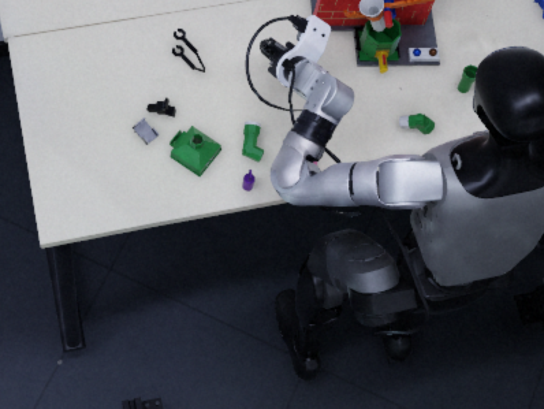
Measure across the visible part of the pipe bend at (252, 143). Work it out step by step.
Physical size ≈ 6.7 cm
Edge pixels: (252, 160), (254, 121)
Size in pixels = √((254 - 252)² + (160 - 121)²) = 39 px
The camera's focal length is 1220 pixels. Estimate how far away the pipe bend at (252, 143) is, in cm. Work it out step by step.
Distance from the camera = focal length · physical size / size in pixels = 1220 · 6.7 / 39 = 209.6 cm
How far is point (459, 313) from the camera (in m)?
2.84
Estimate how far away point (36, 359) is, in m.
2.69
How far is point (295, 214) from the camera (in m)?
2.91
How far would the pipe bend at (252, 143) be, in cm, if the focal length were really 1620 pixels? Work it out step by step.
Distance from the camera = focal length · physical size / size in pixels = 1620 · 6.7 / 39 = 278.3 cm
